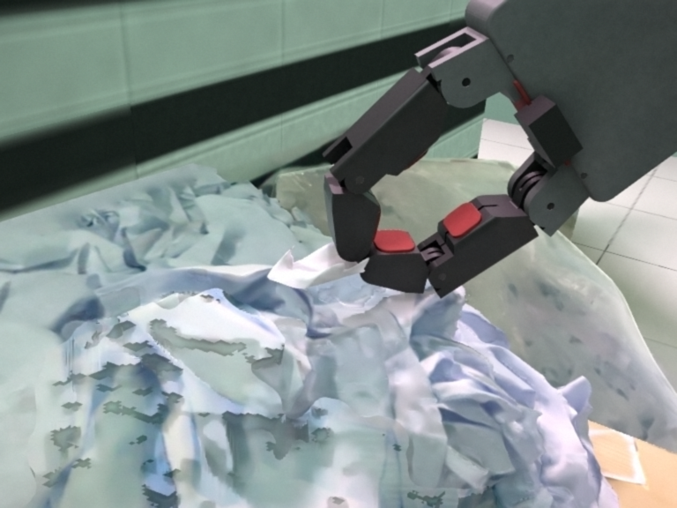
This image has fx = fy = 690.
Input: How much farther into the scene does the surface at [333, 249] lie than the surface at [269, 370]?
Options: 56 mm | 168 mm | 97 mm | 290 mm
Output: 97 mm
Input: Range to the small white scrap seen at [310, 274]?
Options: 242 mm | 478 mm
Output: 478 mm
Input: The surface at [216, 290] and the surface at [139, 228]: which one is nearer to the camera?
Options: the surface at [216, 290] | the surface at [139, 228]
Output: the surface at [216, 290]
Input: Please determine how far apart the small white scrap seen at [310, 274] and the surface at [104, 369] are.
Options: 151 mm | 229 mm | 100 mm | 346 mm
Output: 151 mm
